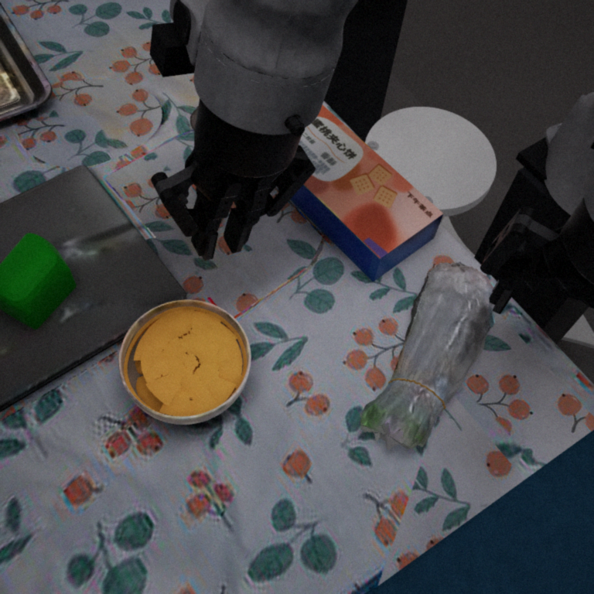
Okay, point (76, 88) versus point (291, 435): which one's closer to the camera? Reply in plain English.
It's point (291, 435).
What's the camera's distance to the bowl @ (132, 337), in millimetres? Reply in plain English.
I'd estimate 665 mm.
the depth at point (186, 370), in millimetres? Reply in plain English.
The camera is 656 mm from point (186, 370).
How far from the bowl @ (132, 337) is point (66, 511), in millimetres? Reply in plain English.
163 mm or so.
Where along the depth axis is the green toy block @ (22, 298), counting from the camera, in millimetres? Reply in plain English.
Depth: 658 mm.
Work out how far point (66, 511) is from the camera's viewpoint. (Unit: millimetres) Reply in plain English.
627 mm.
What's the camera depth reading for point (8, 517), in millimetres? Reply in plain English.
About 621 mm.
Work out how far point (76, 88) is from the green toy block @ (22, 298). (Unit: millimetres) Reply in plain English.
About 338 mm, straight-line.
